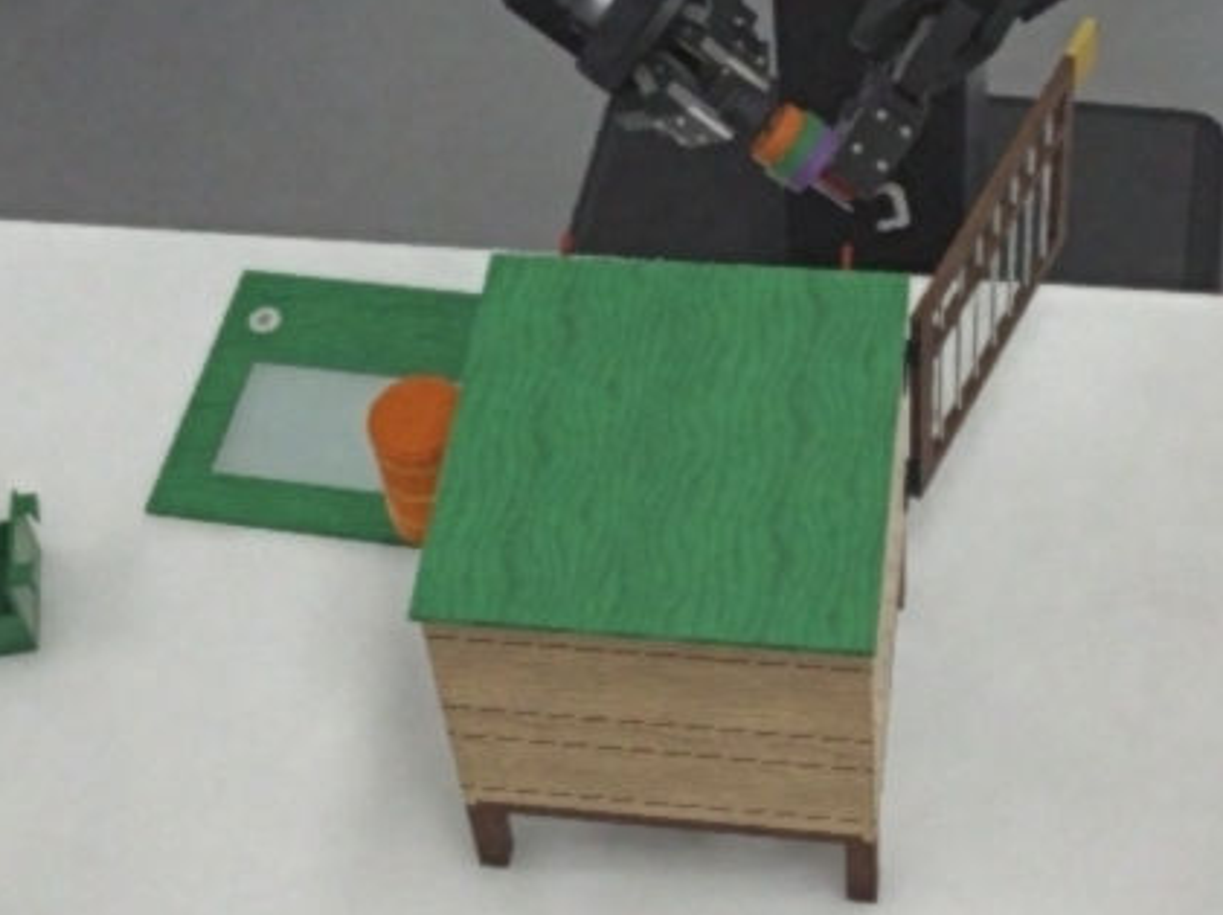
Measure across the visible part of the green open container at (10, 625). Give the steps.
True size ≈ 7.1 cm
Opposite edges: (1, 520), (1, 656)
Apparent size = 656 − 520 = 136 px
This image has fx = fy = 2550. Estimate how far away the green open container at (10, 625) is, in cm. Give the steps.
Distance = focal length × true size ÷ apparent size = 2550 × 7.1 ÷ 136 = 133.1 cm
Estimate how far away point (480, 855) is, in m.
1.177
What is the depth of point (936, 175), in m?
2.026
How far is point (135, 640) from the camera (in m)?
1.292
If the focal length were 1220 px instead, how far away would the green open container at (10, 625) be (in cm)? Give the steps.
Distance = focal length × true size ÷ apparent size = 1220 × 7.1 ÷ 136 = 63.7 cm
